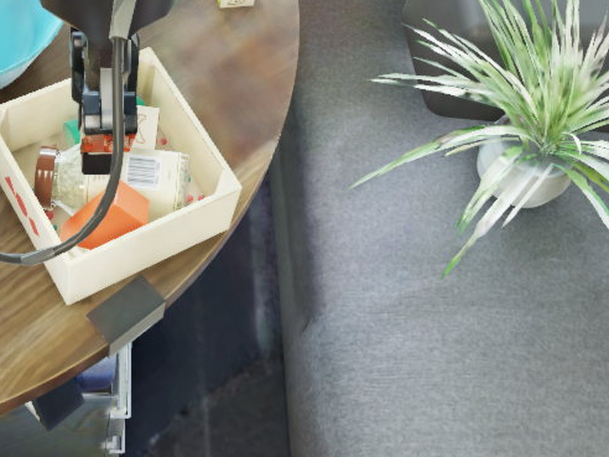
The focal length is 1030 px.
The depth of the surface at x=292, y=338 is 5.2 feet.
The depth of the potted plant at pixel x=547, y=160 is 5.0 feet.
The depth of the surface at x=537, y=134 is 4.9 feet.
The depth of the surface at x=98, y=221 is 1.4 feet.
The depth of the surface at x=321, y=175 is 5.1 feet.
The depth of the surface at x=289, y=382 is 5.3 feet.
Relative to the camera, the surface at x=402, y=121 sits at a depth of 5.3 feet.
